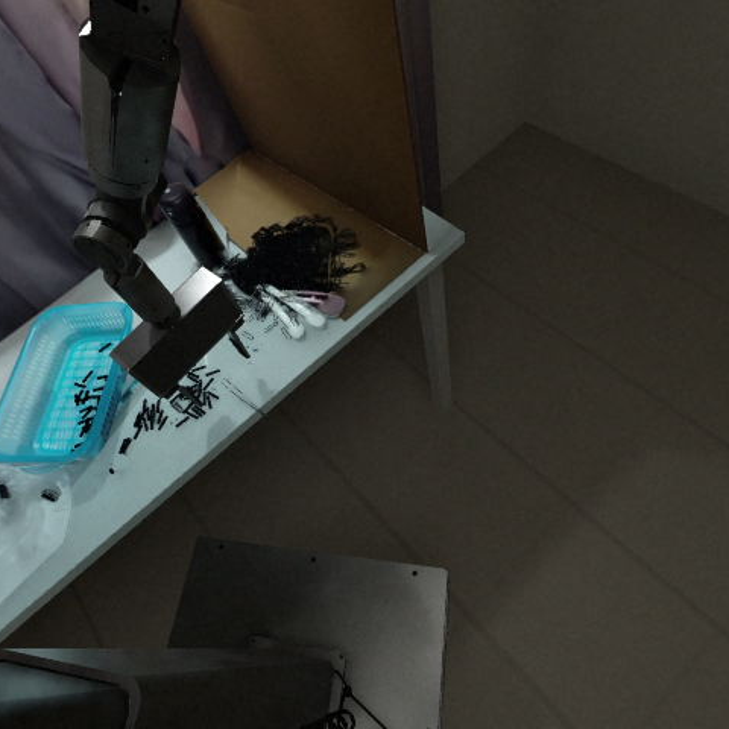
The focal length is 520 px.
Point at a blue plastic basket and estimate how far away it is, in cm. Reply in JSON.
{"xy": [37, 380], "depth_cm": 91.0}
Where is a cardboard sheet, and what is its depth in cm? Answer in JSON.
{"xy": [312, 90], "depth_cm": 79.4}
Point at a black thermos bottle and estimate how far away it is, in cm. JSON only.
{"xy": [204, 237], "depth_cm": 93.0}
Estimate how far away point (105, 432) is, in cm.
83.9
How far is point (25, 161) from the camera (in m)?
0.88
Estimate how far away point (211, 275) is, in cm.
67.6
